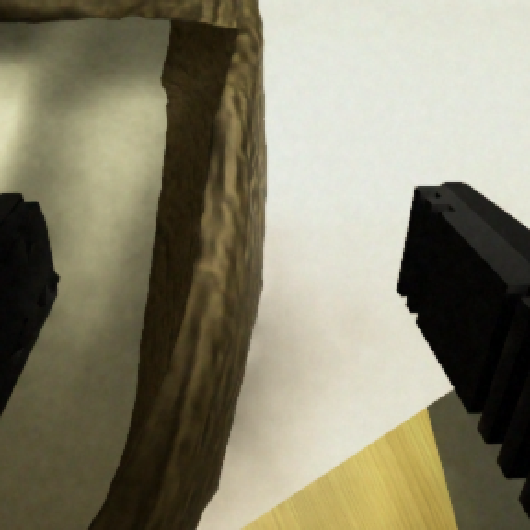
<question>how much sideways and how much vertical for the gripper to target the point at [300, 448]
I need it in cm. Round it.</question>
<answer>Right by 2 centimetres; down by 9 centimetres</answer>
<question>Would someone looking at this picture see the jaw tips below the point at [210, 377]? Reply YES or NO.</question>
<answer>NO</answer>
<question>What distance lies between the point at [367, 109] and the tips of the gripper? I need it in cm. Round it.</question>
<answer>12 centimetres</answer>
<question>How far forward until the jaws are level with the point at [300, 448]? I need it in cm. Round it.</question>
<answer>4 centimetres</answer>
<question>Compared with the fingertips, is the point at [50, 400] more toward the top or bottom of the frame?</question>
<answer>Bottom</answer>
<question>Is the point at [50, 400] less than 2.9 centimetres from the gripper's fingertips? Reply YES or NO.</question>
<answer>NO</answer>
